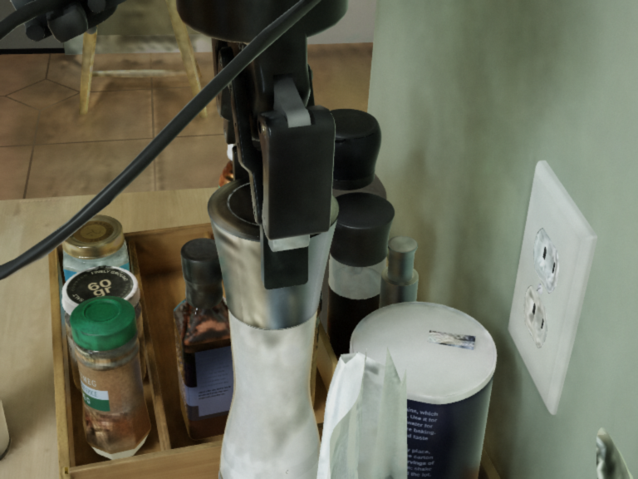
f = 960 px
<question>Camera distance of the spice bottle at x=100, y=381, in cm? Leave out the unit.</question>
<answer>61.7</answer>
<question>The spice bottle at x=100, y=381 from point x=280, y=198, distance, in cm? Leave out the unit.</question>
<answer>27.8</answer>
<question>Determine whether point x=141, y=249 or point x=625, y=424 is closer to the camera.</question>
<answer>point x=625, y=424</answer>
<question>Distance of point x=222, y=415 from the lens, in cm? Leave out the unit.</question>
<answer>67.0</answer>
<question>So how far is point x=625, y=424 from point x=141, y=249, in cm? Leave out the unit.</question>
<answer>48.9</answer>
